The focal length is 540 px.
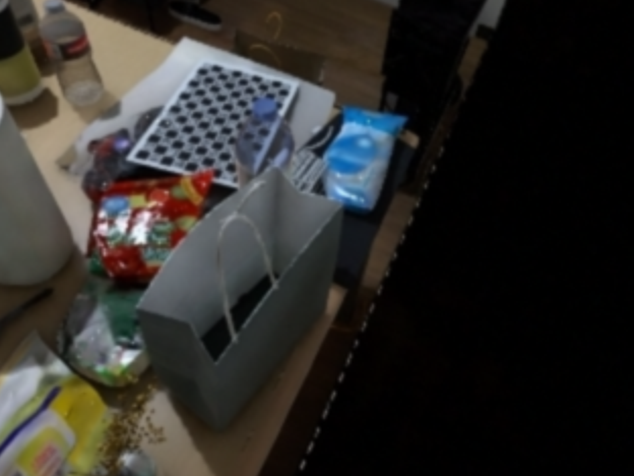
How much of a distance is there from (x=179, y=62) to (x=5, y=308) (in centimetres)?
54.0

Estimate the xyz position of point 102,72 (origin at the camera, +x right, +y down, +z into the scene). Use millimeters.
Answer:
(-410, -323, 1068)

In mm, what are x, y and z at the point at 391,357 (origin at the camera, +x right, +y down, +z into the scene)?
(217, 329, 1604)

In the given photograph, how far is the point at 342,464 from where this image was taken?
1461 millimetres

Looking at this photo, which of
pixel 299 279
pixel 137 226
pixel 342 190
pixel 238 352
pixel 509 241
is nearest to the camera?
pixel 238 352

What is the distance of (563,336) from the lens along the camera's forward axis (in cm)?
165.8

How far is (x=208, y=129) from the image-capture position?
963 mm

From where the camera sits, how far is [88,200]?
36.02 inches

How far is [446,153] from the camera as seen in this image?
201.7 cm

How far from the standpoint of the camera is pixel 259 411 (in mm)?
762

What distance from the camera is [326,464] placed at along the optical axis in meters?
1.460

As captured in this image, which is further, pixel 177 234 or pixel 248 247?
pixel 177 234

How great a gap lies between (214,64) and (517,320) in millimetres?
1183

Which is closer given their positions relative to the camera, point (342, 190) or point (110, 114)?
point (342, 190)

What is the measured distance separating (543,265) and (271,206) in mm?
1363

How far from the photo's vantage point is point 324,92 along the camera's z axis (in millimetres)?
1076

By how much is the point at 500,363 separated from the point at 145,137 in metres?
1.187

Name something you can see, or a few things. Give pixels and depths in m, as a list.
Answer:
- grey paper bag (208, 318): 0.776 m
- folded wagon (411, 90): 1.464 m
